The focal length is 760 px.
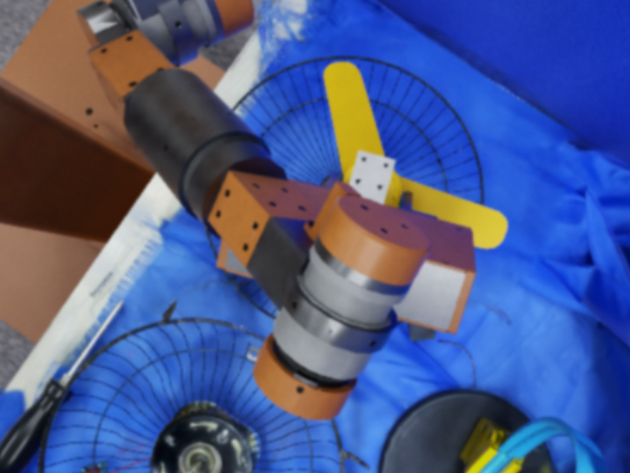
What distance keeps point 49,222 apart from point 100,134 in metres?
0.350

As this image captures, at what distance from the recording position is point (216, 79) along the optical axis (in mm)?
1303

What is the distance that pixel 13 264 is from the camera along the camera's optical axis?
1.302 meters

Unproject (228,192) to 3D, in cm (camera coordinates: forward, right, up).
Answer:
(38.2, -4.3, 2.2)

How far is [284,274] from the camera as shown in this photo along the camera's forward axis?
34.2cm

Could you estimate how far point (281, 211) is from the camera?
36.5cm

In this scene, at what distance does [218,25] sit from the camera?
21.53 inches

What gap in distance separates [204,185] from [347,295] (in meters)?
0.112

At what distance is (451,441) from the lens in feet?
2.501

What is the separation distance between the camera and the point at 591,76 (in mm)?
643

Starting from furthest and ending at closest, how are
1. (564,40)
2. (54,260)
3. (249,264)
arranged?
1. (54,260)
2. (564,40)
3. (249,264)

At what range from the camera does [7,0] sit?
1620 mm

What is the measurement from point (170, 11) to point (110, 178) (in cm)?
58.7

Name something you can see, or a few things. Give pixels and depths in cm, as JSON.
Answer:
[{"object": "black handled screwdriver", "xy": [14, 452], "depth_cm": 76.9}]

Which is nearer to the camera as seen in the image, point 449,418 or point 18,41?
point 449,418

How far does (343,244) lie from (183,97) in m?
0.169

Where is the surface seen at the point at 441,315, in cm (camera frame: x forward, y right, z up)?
(47.2, 7.8, -4.9)

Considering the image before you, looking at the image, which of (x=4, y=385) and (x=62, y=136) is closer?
(x=62, y=136)
